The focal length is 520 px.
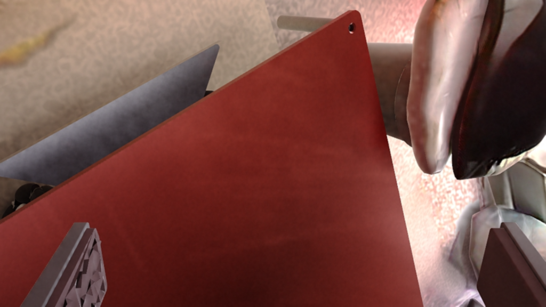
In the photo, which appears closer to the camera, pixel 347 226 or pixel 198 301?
pixel 198 301

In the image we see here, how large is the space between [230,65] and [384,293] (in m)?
0.437

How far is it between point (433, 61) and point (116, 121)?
377 millimetres

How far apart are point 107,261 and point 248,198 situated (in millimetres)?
169

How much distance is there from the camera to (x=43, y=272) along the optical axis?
0.362 ft

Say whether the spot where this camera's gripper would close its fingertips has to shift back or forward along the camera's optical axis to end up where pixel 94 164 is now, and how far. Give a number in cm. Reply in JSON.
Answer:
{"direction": "forward", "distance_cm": 35.1}

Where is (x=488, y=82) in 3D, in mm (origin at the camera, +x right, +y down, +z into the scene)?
(261, -86, 633)

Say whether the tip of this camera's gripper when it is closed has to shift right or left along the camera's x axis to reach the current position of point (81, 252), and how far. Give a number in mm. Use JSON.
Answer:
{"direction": "left", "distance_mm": 48}

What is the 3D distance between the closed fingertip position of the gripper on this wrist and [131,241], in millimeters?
420

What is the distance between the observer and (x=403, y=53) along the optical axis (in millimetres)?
742

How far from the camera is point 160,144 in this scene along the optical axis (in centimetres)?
51.3

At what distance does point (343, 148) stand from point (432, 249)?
0.804 metres

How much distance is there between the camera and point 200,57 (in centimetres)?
67.1

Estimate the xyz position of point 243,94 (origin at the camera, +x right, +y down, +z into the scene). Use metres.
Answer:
(-0.031, -0.064, 0.560)

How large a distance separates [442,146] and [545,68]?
149 millimetres

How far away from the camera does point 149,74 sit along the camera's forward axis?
0.763 m

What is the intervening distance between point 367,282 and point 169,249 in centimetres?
35.7

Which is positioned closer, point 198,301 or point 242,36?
point 198,301

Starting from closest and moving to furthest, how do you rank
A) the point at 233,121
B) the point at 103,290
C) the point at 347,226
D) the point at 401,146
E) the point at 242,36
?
the point at 103,290 → the point at 233,121 → the point at 347,226 → the point at 242,36 → the point at 401,146

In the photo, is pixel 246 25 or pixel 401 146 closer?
pixel 246 25

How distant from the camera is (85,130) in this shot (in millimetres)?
601

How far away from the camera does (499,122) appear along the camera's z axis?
63.9cm

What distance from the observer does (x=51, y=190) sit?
0.464 meters

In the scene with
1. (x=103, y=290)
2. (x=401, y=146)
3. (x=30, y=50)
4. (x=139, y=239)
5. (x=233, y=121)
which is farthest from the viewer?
(x=401, y=146)

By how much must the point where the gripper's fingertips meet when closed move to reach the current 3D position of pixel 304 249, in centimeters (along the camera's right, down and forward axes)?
(3.5, 9.9, 54.9)

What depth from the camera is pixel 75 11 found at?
67.8cm

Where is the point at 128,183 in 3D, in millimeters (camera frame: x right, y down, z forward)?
(-138, 28, 502)
